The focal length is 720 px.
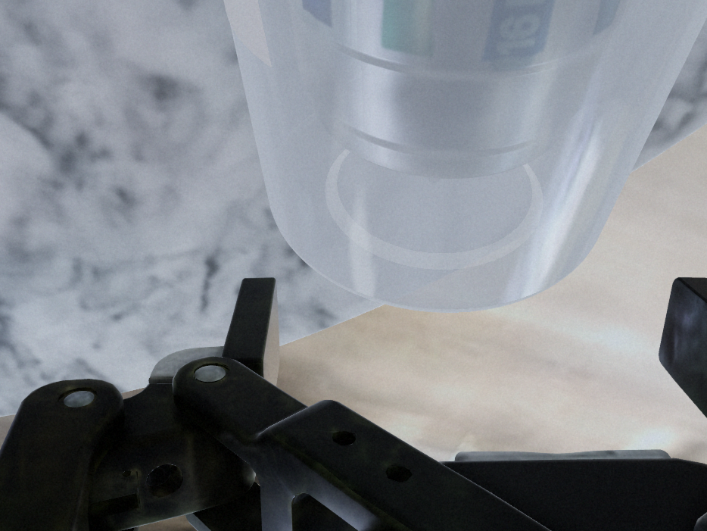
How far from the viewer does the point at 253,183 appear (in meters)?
0.239

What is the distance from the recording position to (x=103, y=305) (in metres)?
0.275

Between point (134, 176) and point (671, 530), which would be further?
point (134, 176)

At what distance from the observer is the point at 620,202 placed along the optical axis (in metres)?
1.207

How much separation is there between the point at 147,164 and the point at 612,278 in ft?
4.011

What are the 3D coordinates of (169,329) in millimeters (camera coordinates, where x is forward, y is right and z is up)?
(286, -73, -25)

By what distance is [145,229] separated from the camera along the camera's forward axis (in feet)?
0.823

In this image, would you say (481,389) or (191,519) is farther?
(481,389)

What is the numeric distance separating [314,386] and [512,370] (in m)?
0.415

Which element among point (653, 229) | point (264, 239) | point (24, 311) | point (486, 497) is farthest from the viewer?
point (653, 229)

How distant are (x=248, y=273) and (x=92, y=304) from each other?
6.2cm

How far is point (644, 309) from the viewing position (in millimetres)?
1387

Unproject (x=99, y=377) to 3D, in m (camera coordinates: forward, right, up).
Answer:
(0.304, -0.107, -0.047)

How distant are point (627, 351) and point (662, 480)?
1480mm

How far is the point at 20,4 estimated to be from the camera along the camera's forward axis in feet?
0.643

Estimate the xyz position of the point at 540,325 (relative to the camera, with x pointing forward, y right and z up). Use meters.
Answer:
(1.407, 0.366, -0.117)

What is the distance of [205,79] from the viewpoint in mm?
213

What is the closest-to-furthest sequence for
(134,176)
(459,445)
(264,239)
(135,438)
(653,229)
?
(135,438) → (134,176) → (264,239) → (653,229) → (459,445)

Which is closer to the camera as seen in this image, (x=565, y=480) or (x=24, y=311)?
(x=565, y=480)

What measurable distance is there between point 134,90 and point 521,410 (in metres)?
1.496

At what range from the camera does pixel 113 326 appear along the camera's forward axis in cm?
28.3

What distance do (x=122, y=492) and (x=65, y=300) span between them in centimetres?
18.3

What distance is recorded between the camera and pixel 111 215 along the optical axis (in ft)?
0.807
